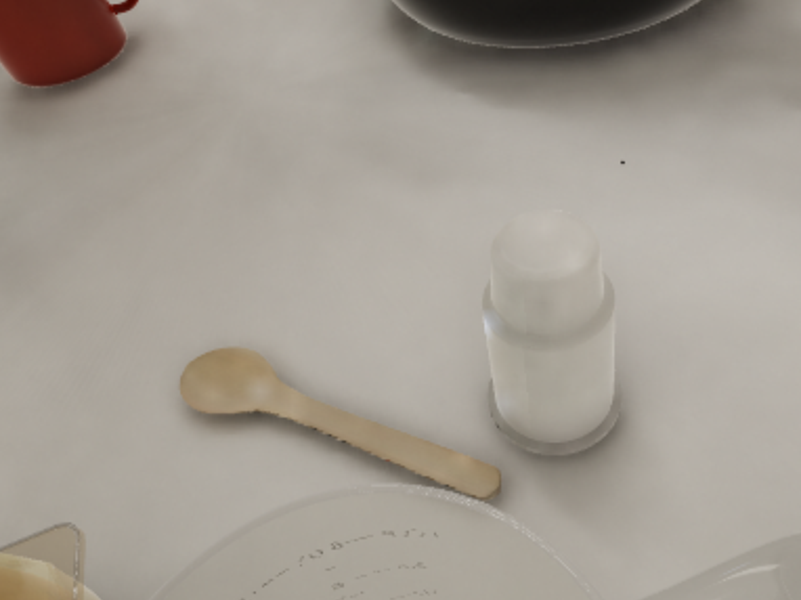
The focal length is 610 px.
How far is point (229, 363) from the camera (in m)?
0.23
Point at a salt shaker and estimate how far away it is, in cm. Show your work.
Position in the image: (569, 395)
Edge pixels: (486, 336), (614, 328)
Span in pixels = √((614 − 486)² + (336 − 328)²) = 128 px
Actual span ≈ 3.3 cm
Depth = focal length × actual span ÷ span in pixels = 610 × 3.3 ÷ 128 = 15.7 cm
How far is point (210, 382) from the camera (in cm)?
22.2
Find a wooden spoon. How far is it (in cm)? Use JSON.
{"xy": [229, 370], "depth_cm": 22.5}
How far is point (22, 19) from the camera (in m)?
0.36
